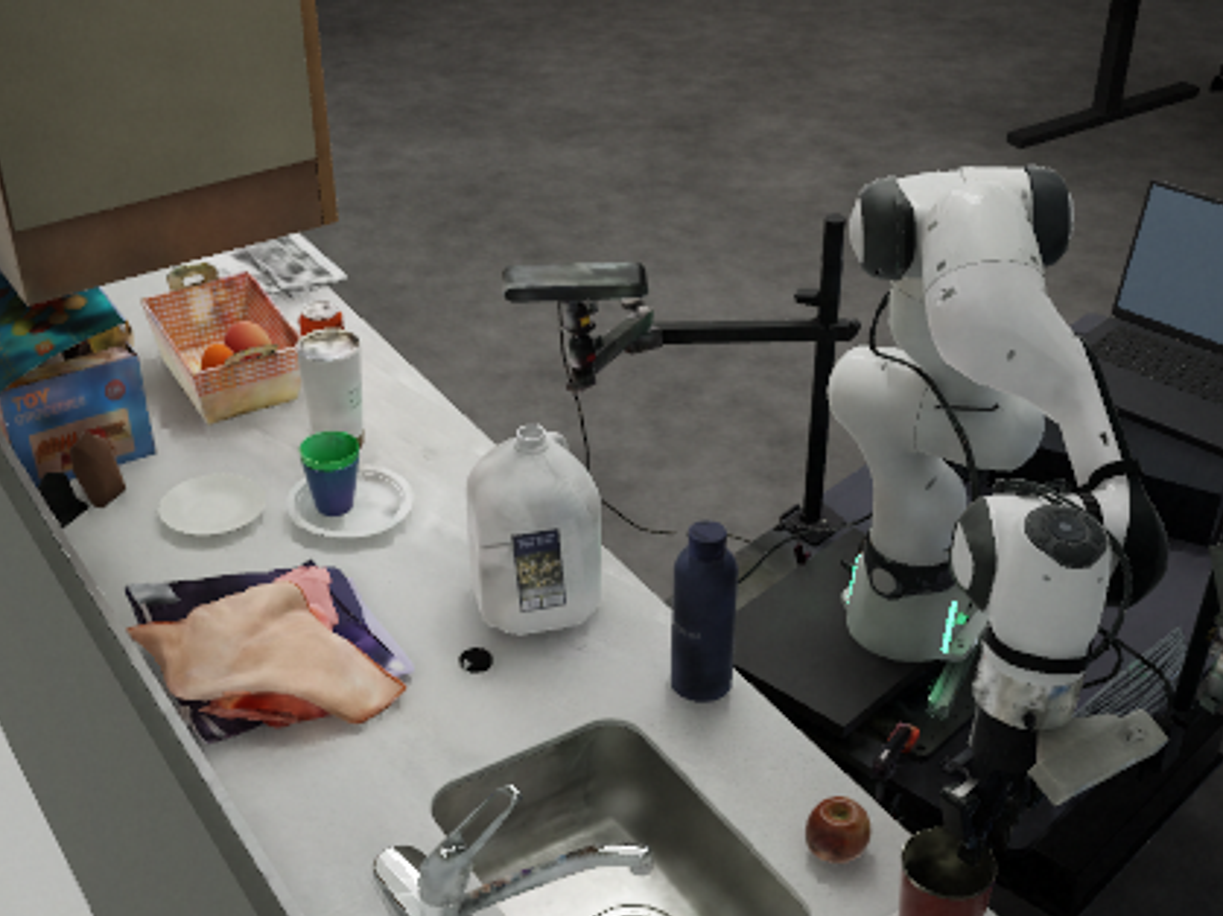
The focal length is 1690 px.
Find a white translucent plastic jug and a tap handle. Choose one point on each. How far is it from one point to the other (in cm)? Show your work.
White translucent plastic jug: pixel (523, 541), depth ≈ 196.2 cm
Tap handle: pixel (442, 891), depth ≈ 161.3 cm
Difference across the image ≈ 33.9 cm
Depth difference = 196.2 - 161.3 = 34.9 cm
Distance = sqrt(difference across the image^2 + depth difference^2) = sqrt(33.9^2 + 34.9^2) = 48.7 cm
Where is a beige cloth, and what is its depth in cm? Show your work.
Pixel: (220, 660)
Edge pixels: (137, 626), (373, 659)
Span in the image = sqrt((373 - 137)^2 + (659 - 626)^2) = 238 px
Real span ≈ 27.3 cm
Depth = focal length * real span / span in the image = 1690 * 27.3 / 238 = 193.9 cm
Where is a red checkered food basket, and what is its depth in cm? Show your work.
Pixel: (237, 386)
Edge pixels: (172, 375), (276, 306)
Span in the image = sqrt((276 - 172)^2 + (375 - 306)^2) = 125 px
Real span ≈ 18.8 cm
Depth = focal length * real span / span in the image = 1690 * 18.8 / 125 = 254.2 cm
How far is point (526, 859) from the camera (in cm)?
196.0
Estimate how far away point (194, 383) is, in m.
2.399
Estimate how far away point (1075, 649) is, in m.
1.395
